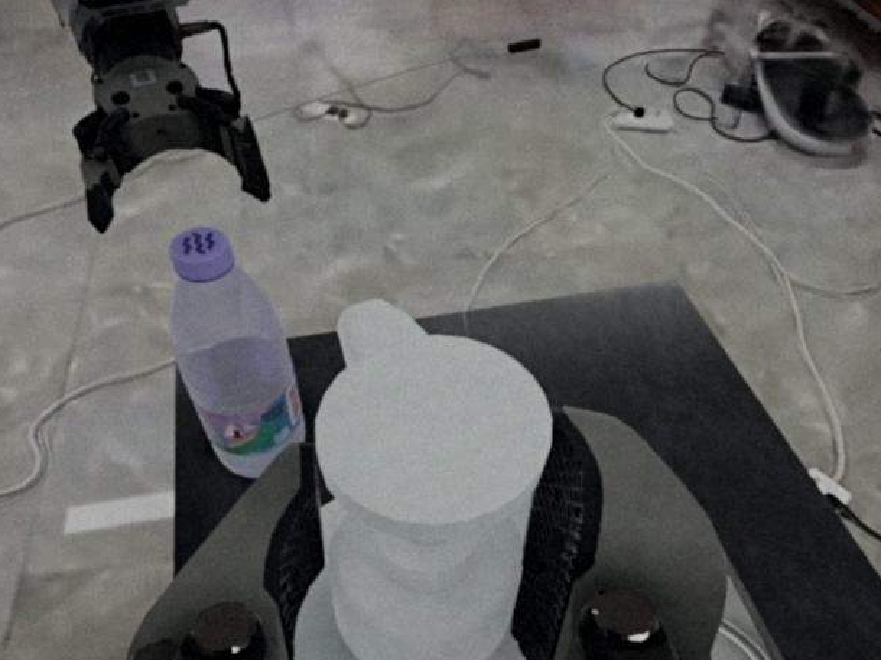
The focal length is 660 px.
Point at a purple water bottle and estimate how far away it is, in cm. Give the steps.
Location: (217, 327)
Opposite edges: (185, 382), (290, 356)
Size in the image = sqrt((290 - 185)**2 + (382 - 356)**2) = 108 px
Physical size ~ 6.8 cm
Depth = focal length * physical size / size in the image = 660 * 6.8 / 108 = 41.6 cm
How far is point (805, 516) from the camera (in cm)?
49.1
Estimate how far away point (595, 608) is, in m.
0.080
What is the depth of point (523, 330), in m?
0.608
